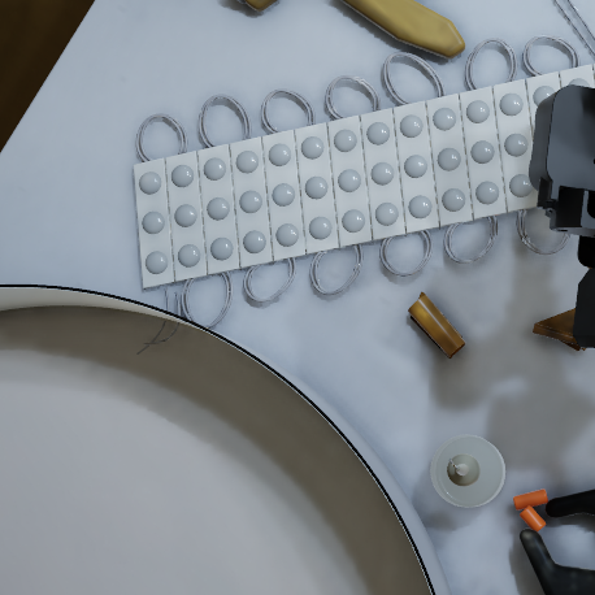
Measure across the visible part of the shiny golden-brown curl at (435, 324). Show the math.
Real size ≈ 3.8 cm
Edge pixels: (414, 302), (459, 349)
Size in the image = √((459 - 414)² + (349 - 302)²) = 65 px
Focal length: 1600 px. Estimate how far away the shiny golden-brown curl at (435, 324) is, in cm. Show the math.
Distance from the camera = focal length × real size / size in the image = 1600 × 3.8 / 65 = 93.5 cm
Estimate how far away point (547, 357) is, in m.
0.94
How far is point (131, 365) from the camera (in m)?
0.96
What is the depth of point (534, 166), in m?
0.76
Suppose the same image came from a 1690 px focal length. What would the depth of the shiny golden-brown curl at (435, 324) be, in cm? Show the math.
Distance from the camera = focal length × real size / size in the image = 1690 × 3.8 / 65 = 98.8 cm
